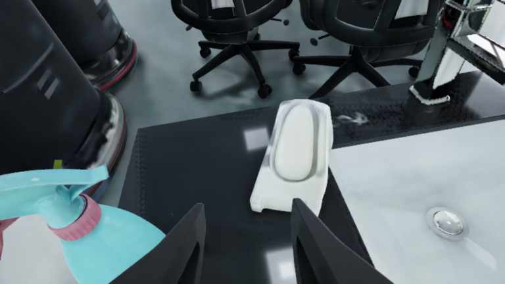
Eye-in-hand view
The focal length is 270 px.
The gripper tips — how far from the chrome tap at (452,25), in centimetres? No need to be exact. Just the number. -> 40
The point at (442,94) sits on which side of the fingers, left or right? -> right
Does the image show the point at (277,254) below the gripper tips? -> yes
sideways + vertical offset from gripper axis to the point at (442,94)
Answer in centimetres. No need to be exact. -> right by 31 / down by 7
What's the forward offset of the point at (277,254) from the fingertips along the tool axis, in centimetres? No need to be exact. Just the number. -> 11
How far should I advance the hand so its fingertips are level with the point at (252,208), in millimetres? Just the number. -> 160
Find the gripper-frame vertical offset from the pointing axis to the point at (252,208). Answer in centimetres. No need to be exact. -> down by 16
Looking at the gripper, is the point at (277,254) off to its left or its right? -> right
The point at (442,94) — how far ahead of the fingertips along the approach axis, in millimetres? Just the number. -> 321
